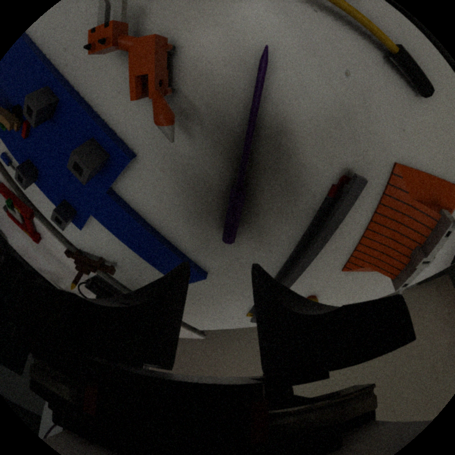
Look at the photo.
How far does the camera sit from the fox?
Approx. 8.6 cm
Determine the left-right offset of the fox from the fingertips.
Left 4.4 cm
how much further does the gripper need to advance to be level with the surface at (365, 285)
Approx. 3.1 cm
